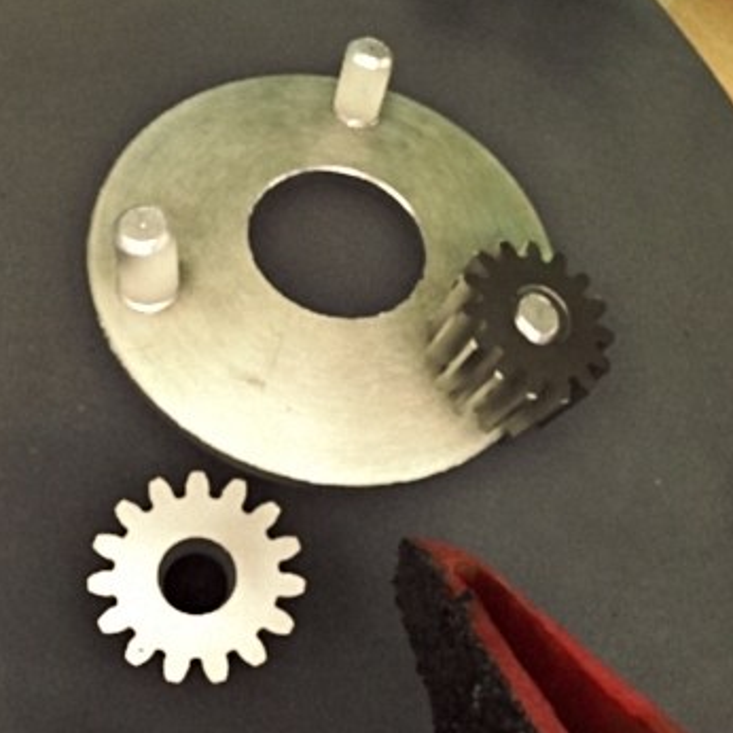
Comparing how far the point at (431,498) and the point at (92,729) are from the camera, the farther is the point at (431,498).
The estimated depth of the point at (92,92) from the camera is 186 millimetres.
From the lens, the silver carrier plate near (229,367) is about 150 millimetres away.
